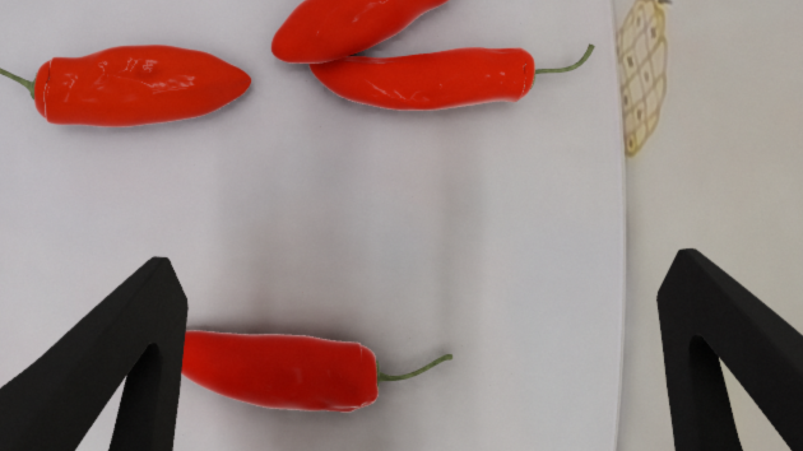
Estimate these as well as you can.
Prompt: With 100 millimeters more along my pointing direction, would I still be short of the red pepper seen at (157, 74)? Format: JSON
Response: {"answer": true}

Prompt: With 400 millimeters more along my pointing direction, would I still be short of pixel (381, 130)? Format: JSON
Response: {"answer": false}

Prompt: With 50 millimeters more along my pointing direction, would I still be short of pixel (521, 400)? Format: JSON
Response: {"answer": true}

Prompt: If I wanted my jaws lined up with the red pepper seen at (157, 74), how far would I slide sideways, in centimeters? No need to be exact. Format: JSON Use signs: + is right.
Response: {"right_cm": -14}

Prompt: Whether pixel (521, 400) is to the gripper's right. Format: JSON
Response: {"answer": true}

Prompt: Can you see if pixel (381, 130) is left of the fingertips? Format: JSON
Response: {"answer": true}

